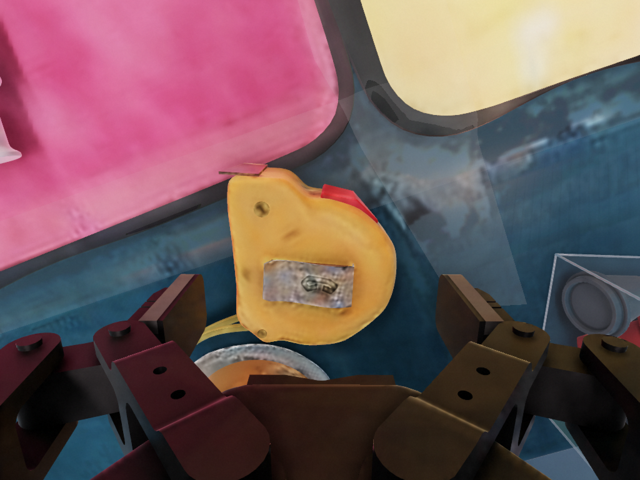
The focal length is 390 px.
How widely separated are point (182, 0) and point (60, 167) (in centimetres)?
8.7

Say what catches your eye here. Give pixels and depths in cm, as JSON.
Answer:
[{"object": "orange tape measure", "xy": [291, 229], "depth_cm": 14.9}]

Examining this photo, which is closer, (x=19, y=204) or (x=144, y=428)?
(x=144, y=428)

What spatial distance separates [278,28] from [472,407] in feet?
0.49

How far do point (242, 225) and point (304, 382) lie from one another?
0.08 metres

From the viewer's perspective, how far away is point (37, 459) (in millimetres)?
85

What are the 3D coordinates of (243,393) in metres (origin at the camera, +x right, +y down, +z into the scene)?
(-0.015, 0.030, 0.078)

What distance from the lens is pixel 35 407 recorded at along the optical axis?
0.299ft

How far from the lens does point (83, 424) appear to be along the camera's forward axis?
215 mm

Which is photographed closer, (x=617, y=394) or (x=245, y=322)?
(x=617, y=394)

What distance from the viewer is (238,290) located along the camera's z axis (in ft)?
0.52

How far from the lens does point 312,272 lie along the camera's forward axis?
0.489 ft

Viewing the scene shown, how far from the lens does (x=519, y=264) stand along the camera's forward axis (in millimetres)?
192

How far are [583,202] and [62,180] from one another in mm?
235

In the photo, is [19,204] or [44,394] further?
[19,204]

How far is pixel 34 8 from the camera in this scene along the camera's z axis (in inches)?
6.02

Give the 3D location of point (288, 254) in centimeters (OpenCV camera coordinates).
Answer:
(-1.2, 0.6, 15.2)

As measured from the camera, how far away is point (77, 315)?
19.6 cm
